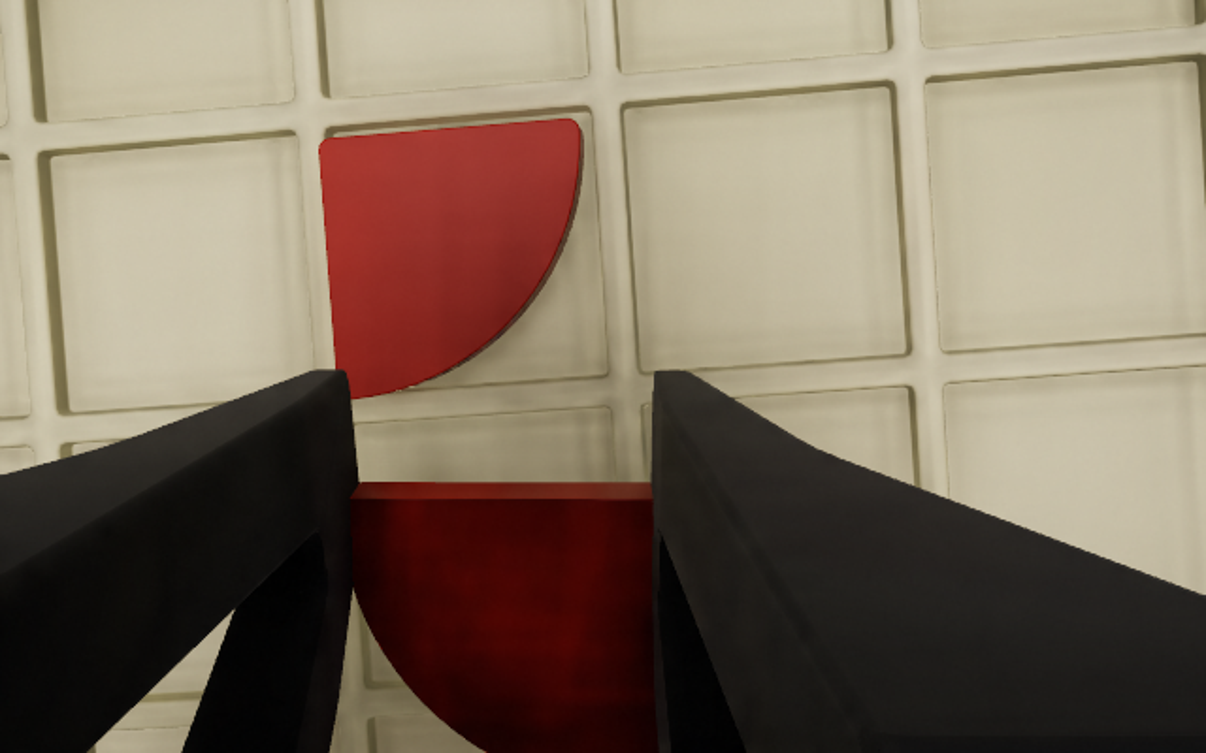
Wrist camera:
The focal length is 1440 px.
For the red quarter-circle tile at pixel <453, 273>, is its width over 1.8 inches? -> no
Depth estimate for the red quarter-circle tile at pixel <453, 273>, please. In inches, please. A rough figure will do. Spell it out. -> five inches
